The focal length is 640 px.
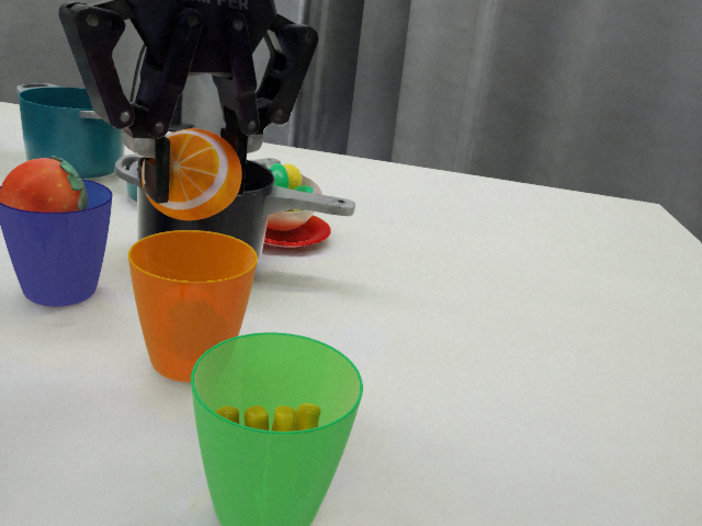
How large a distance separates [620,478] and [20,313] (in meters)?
0.41

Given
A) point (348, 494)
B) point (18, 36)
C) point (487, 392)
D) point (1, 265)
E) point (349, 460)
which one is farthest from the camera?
point (18, 36)

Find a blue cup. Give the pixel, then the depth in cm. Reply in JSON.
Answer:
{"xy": [70, 267], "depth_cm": 45.6}

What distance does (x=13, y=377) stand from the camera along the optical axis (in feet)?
1.29

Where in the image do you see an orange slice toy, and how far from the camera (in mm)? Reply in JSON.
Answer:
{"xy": [210, 186], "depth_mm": 361}

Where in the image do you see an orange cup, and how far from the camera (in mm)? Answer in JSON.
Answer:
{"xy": [203, 278], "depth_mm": 442}

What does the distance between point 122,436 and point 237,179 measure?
159mm

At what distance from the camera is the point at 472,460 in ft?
1.24

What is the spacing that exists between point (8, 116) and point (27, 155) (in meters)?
0.26

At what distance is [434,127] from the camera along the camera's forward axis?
4.749 ft

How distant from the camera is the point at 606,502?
362 mm

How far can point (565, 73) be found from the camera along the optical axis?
1.36 meters

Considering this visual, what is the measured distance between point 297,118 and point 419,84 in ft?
0.93

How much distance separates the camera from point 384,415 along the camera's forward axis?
1.336 ft

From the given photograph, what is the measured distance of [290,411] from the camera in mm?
318

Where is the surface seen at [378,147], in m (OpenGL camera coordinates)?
(0.065, 0.269, -1.489)

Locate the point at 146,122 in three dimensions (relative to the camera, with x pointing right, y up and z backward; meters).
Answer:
(-0.108, 0.074, -0.338)

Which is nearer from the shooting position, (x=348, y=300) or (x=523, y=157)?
(x=348, y=300)

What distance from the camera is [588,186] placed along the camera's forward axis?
4.649ft
